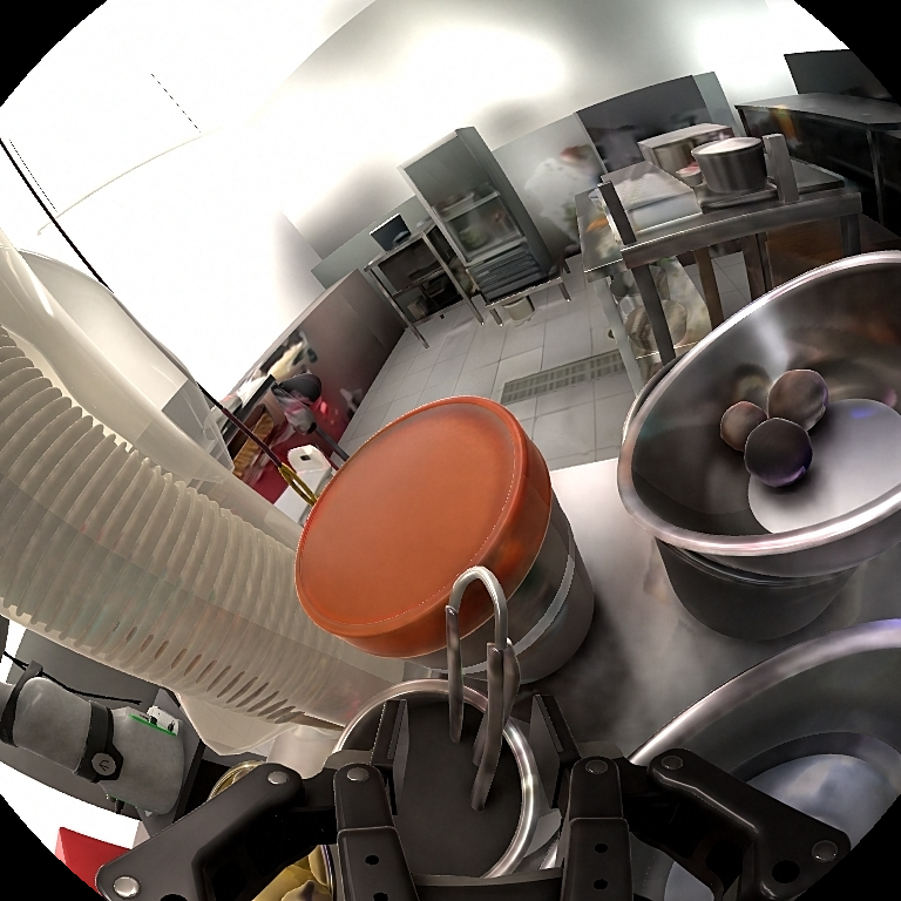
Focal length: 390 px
the point at x=818, y=425 ahead of fingertips along the gripper's pointing direction (millimeters): 9
remaining end effector advance to the point at x=681, y=455 (millimeters): 56
the point at x=577, y=717 forward offset from the gripper tips along the tool axis (millimeters): 89
